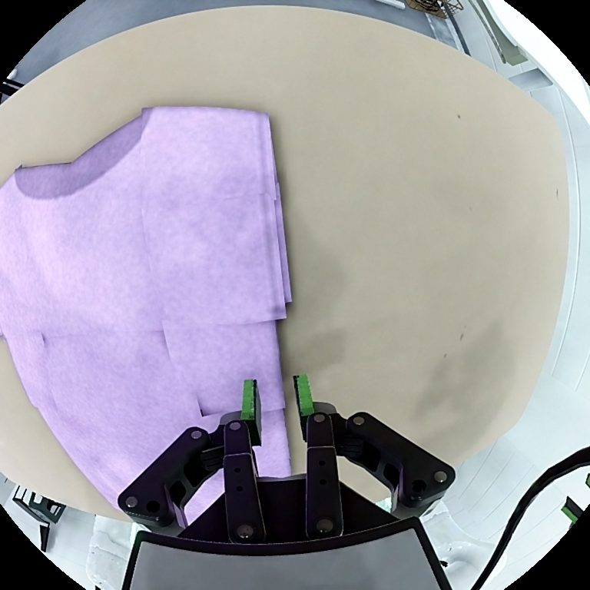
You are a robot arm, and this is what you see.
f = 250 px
<question>How far is the point at (444, 236) to the point at (422, 488)?
A. 4 inches
B. 7 inches</question>
<answer>B</answer>
<question>When you look at this photo, can you tell me which of the two, the point at (333, 157) or the point at (422, 488), is positioned farther away from the camera that took it?
A. the point at (333, 157)
B. the point at (422, 488)</question>
<answer>A</answer>
<question>Give me the depth of the point at (81, 364).
A. 11 inches
B. 5 inches</question>
<answer>B</answer>
<question>Distance, the point at (293, 230) to the point at (162, 333)?
A. 4 inches
B. 3 inches</question>
<answer>A</answer>
<question>Between the point at (162, 333) and the point at (444, 236), which is at greater depth?
A. the point at (162, 333)
B. the point at (444, 236)</question>
<answer>B</answer>
<question>How far away from the viewer does the point at (59, 422) sit?
A. 12 inches
B. 6 inches
C. 1 inch
D. 3 inches</question>
<answer>B</answer>
<question>the depth at the point at (293, 230)?
A. 6 inches
B. 4 inches</question>
<answer>A</answer>
